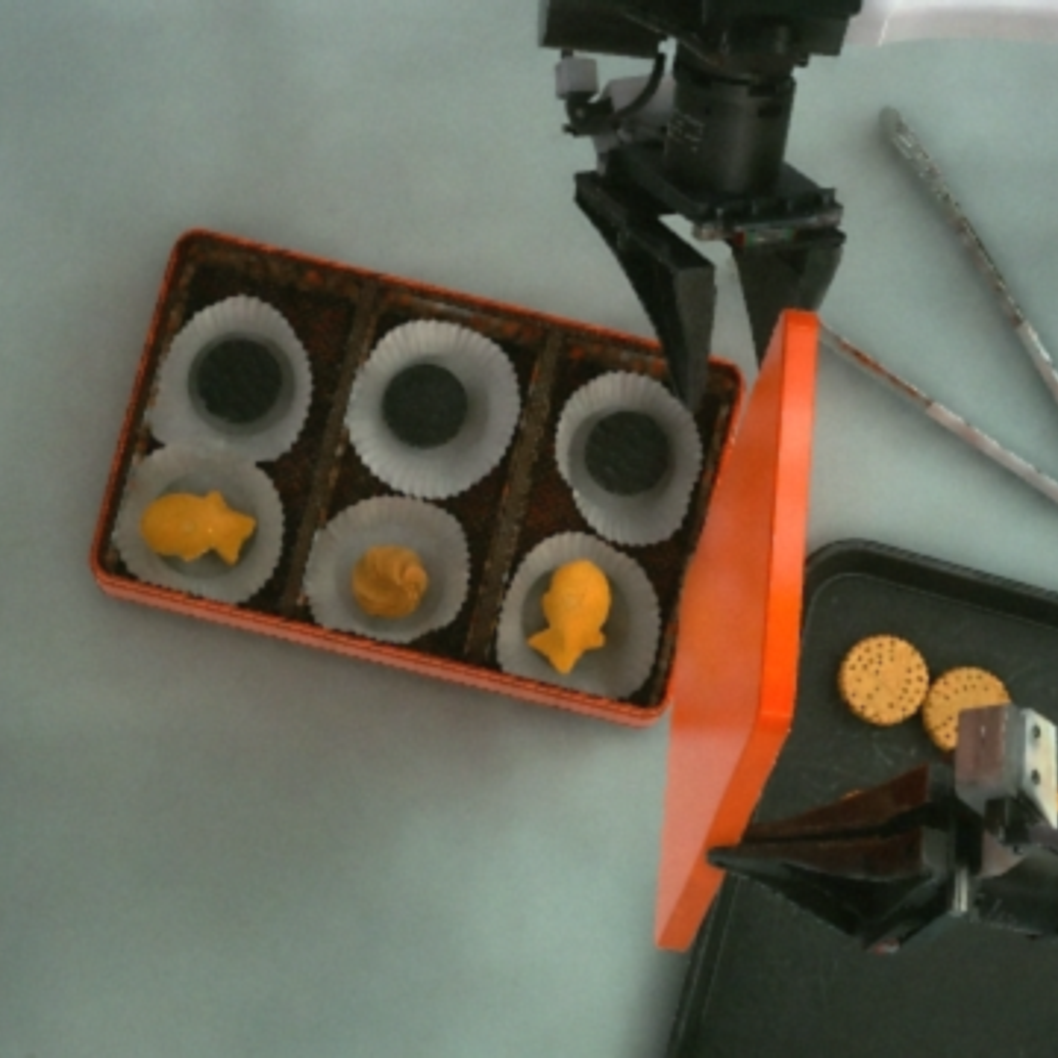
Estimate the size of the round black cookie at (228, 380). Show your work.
Physical span ≈ 4.6 cm
Edges: (196, 380), (282, 380)
Span in pixels = 282 - 196 = 86 px
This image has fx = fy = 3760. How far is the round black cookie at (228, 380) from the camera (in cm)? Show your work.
Depth = focal length × physical span / span in pixels = 3760 × 4.6 / 86 = 201.1 cm
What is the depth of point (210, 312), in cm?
205.5
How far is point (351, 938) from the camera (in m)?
2.025
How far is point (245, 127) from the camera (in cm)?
209.2
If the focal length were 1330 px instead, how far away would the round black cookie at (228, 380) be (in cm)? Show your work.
Depth = focal length × physical span / span in pixels = 1330 × 4.6 / 86 = 71.1 cm
